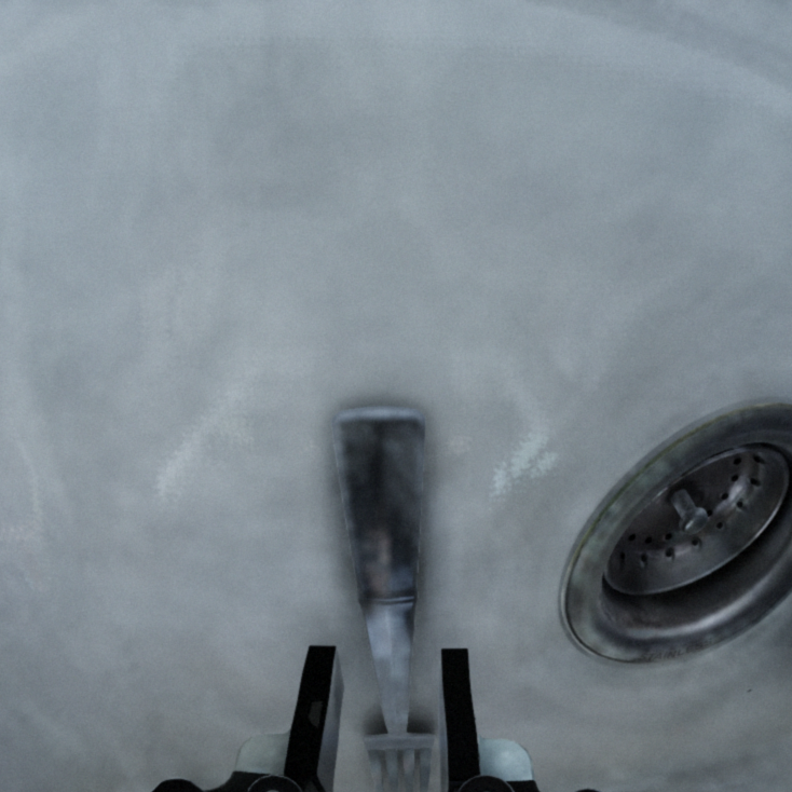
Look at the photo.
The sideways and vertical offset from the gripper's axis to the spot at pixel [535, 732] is 0.06 meters right and 0.08 meters down.
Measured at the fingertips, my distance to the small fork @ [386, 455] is 0.06 meters.
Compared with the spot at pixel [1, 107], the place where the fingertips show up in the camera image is lower.
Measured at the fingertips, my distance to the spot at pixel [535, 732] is 0.10 meters.
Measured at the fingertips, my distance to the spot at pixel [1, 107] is 0.17 meters.
